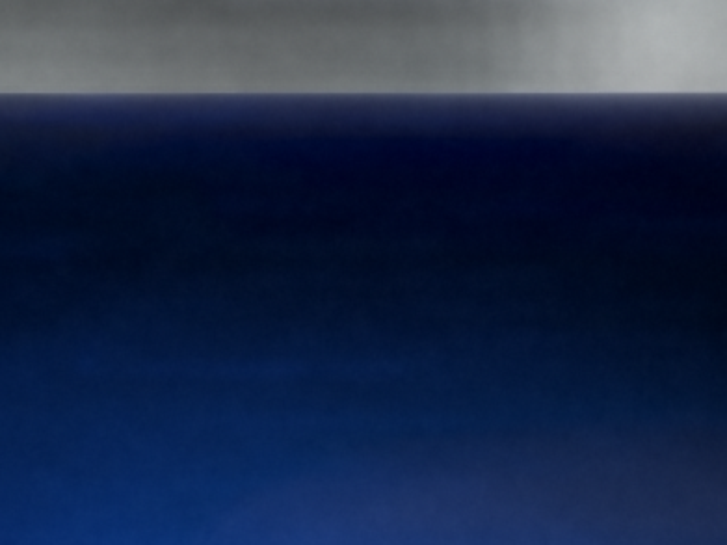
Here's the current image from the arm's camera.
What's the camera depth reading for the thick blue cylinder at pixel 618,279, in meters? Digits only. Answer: 0.085
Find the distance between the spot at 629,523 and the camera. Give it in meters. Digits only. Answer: 0.087
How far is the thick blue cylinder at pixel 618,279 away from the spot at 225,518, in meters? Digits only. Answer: 0.025
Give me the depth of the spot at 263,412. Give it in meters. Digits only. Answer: 0.083
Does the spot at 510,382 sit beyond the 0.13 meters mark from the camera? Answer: no
